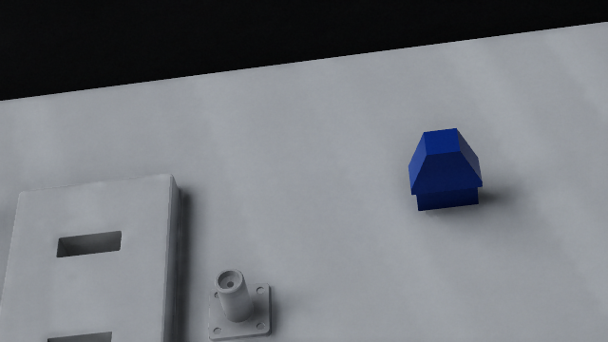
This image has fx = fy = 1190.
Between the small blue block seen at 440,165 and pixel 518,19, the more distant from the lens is pixel 518,19.
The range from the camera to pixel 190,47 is 43.0 cm.
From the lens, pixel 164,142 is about 39.1 cm away.
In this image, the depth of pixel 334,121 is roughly 38.6 cm.
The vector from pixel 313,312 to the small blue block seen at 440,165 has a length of 5.5 cm.
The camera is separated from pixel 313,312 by 33.9 cm.
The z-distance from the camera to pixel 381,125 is 38.2 cm.
